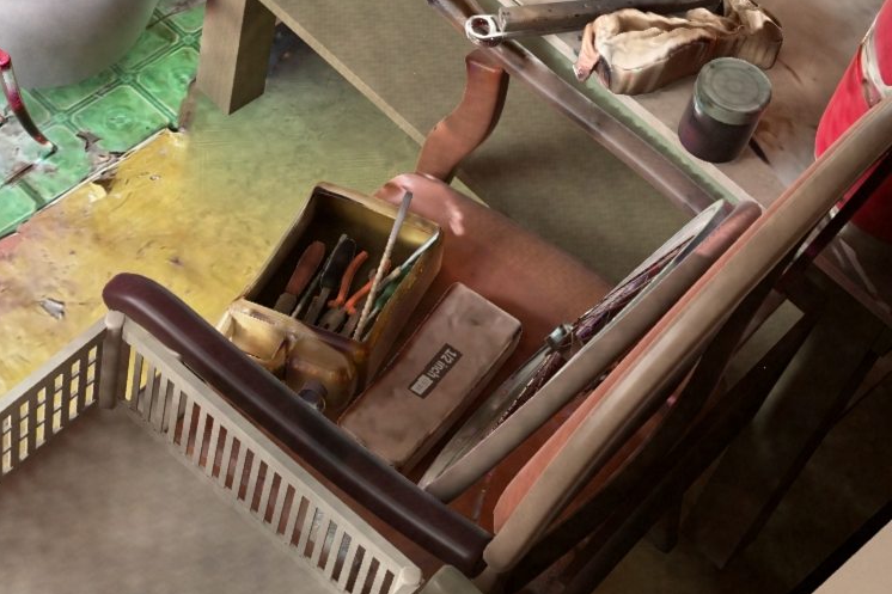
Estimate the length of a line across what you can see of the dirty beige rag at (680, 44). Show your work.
Physical size ≈ 25.9 cm
Edges: (577, 59), (781, 30)
Apparent size = √((781 − 577)² + (59 − 30)²) = 206 px
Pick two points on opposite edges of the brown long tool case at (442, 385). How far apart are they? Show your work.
Physical size ≈ 11.0 cm
Edges: (400, 350), (468, 407)
Apparent size = √((468 − 400)² + (407 − 350)²) = 89 px
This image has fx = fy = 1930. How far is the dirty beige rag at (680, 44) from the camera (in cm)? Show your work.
Distance = focal length × physical size / apparent size = 1930 × 25.9 / 206 = 242.7 cm
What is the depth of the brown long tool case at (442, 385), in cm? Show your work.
Distance = focal length × physical size / apparent size = 1930 × 11.0 / 89 = 238.5 cm
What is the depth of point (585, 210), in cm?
280.5
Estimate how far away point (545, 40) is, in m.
2.523
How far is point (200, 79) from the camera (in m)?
3.262
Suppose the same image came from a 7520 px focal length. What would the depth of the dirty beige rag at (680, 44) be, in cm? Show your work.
Distance = focal length × physical size / apparent size = 7520 × 25.9 / 206 = 945.5 cm
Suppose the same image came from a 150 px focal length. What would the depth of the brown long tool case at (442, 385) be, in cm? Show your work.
Distance = focal length × physical size / apparent size = 150 × 11.0 / 89 = 18.5 cm
